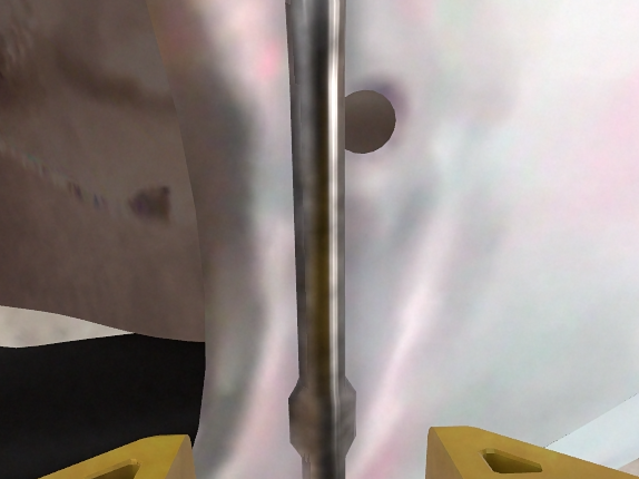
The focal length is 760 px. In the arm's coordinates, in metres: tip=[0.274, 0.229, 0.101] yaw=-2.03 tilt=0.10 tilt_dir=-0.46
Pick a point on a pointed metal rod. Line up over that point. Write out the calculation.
Pointed metal rod: at (318, 51)
Spot straight below the gripper: (303, 396)
Gap right in the image ≈ 0.003 m
Gap up in the image ≈ 0.048 m
Image right, in the arm's axes = (cos(yaw), sin(yaw)) = (cos(-2.03), sin(-2.03)) = (-0.443, -0.896)
Image up, in the arm's axes = (-sin(yaw), cos(yaw)) = (0.896, -0.443)
Move = gap right × image right + gap up × image up = 0.003 × (-0.443, -0.896) + 0.048 × (0.896, -0.443) = (0.042, -0.024) m
Goal = tip + move = (0.274, 0.229) + (0.042, -0.024) = (0.316, 0.205) m
Distance to move = √(0.042² + (-0.024)²) = 0.048 m
Lined up to begin with (within 0.02 m)? 0.048 ≥ 0.02, so no
